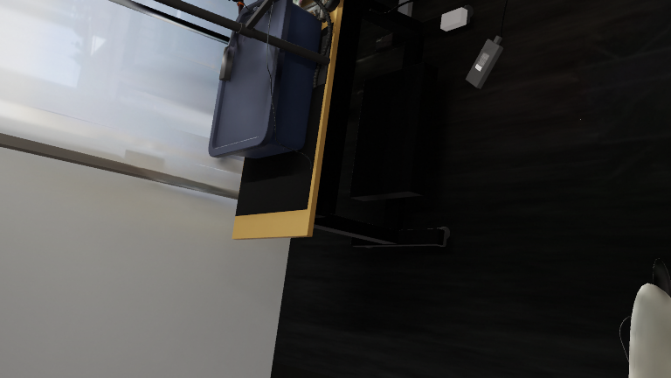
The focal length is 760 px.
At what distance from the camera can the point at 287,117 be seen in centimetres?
295.8

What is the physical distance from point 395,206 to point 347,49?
74.6cm

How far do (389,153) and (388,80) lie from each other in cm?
37.8

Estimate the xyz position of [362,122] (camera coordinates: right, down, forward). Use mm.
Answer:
(130, -323, 3700)

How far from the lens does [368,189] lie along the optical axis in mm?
3544

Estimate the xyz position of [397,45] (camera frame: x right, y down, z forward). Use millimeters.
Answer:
(311, -725, 3813)

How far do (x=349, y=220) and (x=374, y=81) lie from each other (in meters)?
0.771

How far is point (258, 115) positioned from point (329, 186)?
48.6 centimetres

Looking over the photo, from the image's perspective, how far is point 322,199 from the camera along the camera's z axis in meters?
3.225

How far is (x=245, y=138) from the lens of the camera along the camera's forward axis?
118.78 inches

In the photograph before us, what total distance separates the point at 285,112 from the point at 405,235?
865 millimetres

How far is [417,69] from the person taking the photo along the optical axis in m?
3.441

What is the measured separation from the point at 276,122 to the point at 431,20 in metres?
1.118

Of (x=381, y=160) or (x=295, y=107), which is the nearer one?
(x=295, y=107)

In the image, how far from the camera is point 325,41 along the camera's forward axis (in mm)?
3049

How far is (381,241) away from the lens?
344.3 cm

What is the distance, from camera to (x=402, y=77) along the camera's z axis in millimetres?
3518

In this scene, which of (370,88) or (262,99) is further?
(370,88)

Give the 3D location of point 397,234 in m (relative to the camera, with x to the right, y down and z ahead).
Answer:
(0.286, 0.210, 3.464)

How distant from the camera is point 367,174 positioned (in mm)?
3575

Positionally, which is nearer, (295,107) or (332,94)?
(295,107)

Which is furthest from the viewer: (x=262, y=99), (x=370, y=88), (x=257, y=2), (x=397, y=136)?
(x=370, y=88)

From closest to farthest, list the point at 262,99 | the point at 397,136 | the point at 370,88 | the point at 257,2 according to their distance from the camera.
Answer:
the point at 262,99, the point at 257,2, the point at 397,136, the point at 370,88
